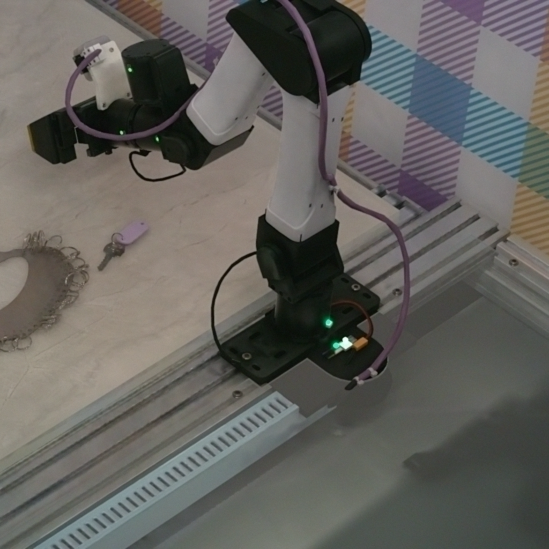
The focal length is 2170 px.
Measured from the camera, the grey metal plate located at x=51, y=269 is 2.50 m away.
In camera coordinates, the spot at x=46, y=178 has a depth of 2.62 m.
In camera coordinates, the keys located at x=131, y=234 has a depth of 2.55 m.
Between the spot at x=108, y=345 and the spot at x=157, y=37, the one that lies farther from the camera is the spot at x=157, y=37.
